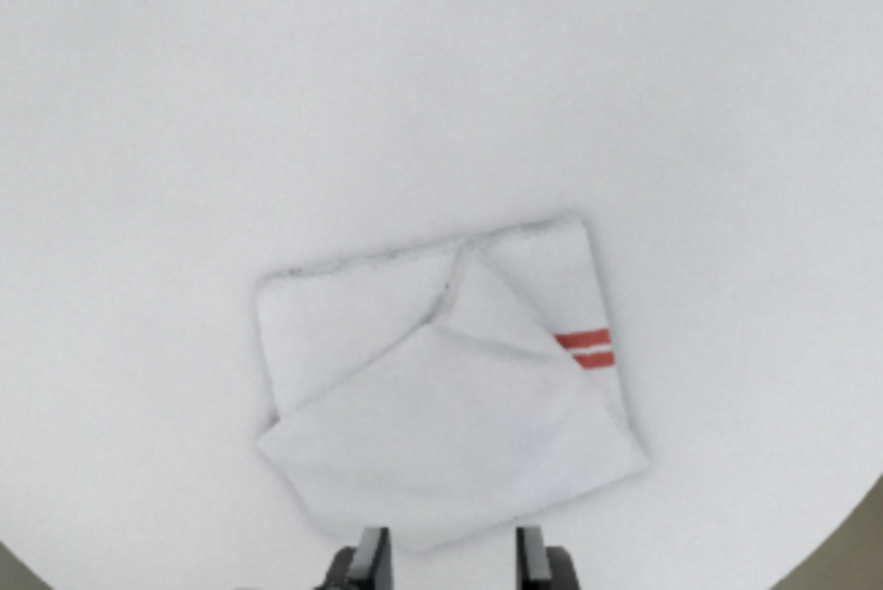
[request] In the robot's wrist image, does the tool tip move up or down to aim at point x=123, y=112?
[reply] Up.
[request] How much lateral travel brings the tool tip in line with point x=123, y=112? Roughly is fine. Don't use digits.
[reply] Left: ten inches.
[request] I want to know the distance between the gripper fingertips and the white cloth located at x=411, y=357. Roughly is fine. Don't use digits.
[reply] Eleven inches.
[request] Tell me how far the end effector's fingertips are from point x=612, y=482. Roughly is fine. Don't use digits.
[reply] Thirteen inches.
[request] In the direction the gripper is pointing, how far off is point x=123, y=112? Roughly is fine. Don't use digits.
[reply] Twelve inches.
